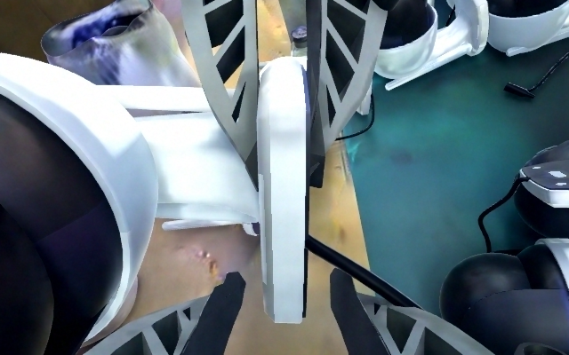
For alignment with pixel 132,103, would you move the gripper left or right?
left

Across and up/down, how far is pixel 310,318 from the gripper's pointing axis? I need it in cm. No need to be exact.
right: 3 centimetres and down: 14 centimetres

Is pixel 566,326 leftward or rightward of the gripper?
right

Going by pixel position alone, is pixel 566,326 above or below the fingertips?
below

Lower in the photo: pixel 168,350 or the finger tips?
pixel 168,350

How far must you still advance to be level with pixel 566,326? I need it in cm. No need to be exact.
approximately 9 centimetres

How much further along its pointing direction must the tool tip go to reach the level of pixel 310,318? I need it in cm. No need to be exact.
approximately 22 centimetres

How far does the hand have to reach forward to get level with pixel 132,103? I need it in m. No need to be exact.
approximately 0.04 metres

